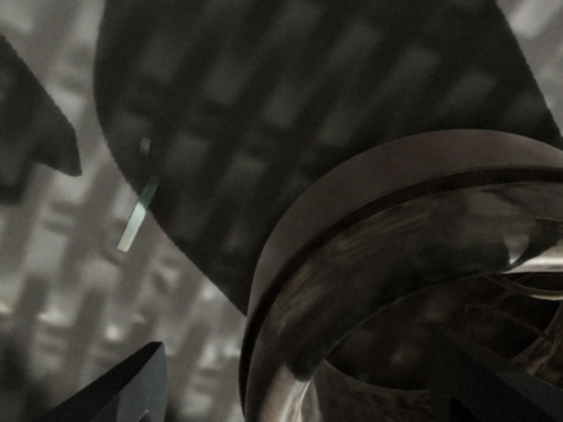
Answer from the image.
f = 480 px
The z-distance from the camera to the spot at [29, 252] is 14.0 centimeters.
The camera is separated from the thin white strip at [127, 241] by 13.8 centimeters.
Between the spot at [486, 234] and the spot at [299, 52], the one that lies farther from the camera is the spot at [299, 52].
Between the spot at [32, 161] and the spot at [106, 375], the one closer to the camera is the spot at [106, 375].
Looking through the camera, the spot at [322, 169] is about 13.3 centimeters away.
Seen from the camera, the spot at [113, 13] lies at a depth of 11.4 centimeters.
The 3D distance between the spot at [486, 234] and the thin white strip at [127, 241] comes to 10.0 centimeters.
